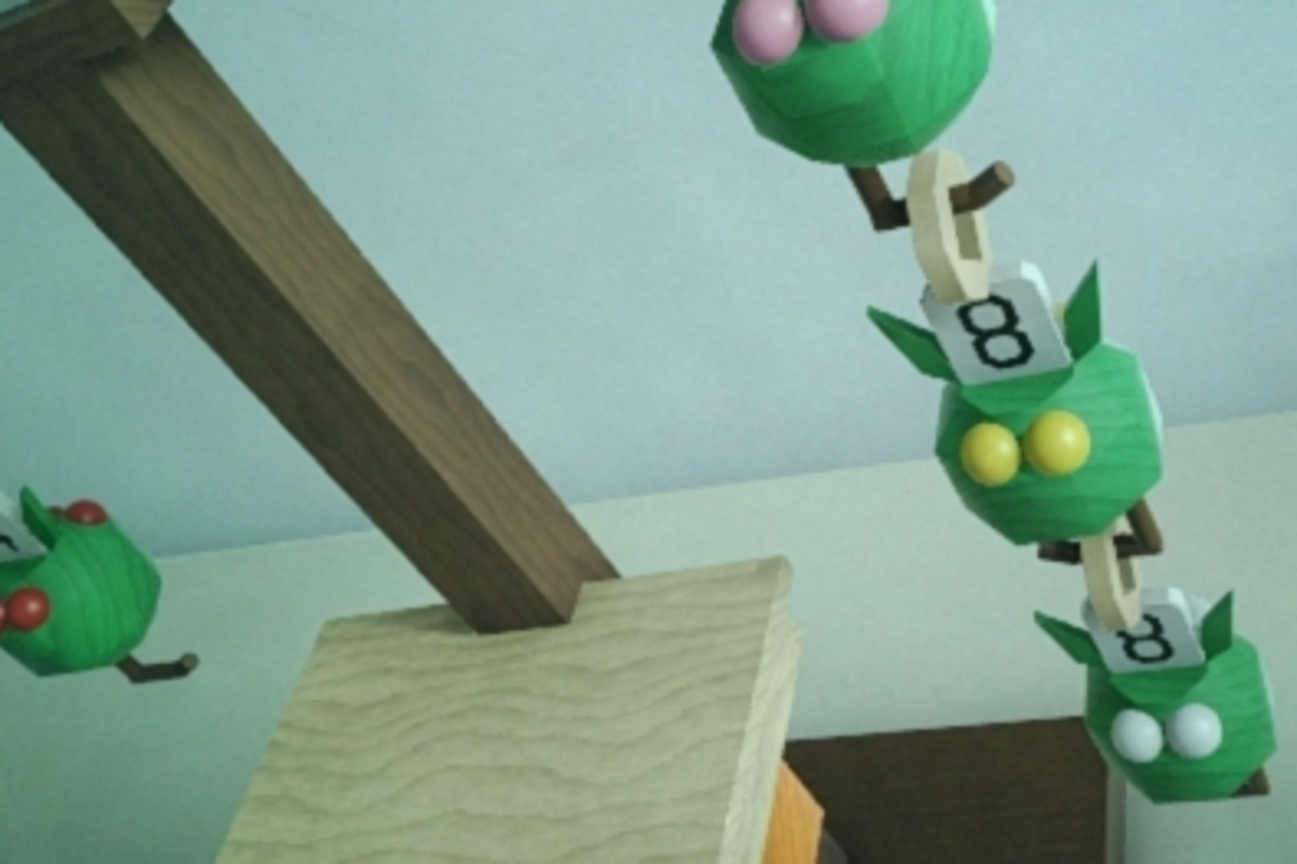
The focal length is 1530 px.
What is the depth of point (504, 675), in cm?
32.1
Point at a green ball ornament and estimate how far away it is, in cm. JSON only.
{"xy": [73, 589], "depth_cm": 35.7}
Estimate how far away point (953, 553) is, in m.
0.510
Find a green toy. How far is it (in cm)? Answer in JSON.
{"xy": [1177, 668], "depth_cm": 31.1}
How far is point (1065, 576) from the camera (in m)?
0.484
